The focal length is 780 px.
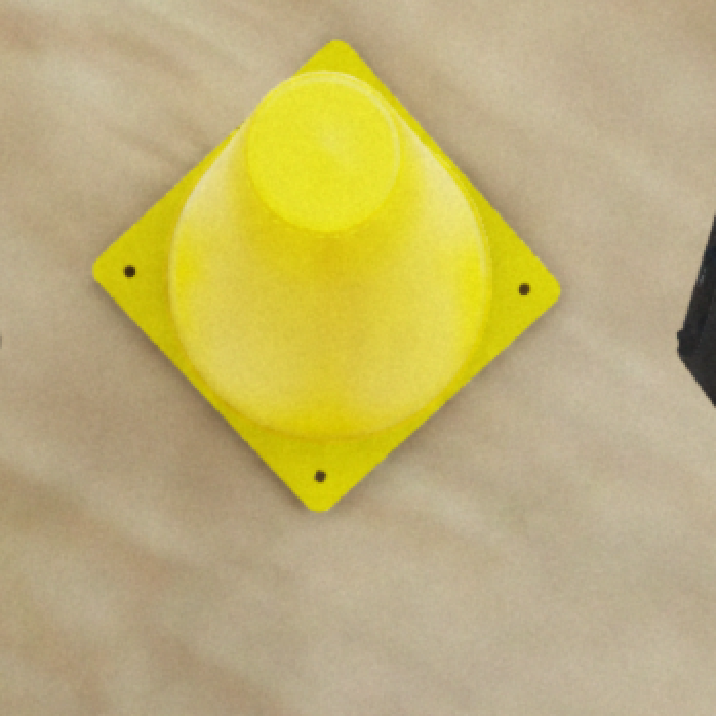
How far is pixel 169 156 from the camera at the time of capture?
0.30m

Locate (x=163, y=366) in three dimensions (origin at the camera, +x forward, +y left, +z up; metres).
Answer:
(0.298, 0.075, -0.004)

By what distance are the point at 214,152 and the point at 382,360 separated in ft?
0.43

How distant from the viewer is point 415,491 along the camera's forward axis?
300 millimetres

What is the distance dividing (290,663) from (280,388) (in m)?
0.13

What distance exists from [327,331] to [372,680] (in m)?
0.18

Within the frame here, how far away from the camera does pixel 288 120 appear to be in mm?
127

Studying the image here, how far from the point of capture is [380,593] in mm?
299

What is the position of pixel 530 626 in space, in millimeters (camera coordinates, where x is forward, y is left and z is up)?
(301, -68, -107)

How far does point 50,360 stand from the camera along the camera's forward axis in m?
0.30

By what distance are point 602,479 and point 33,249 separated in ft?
0.77

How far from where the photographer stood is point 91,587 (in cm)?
29.5

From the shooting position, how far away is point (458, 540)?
0.986ft

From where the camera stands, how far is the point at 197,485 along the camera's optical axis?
29.7 cm
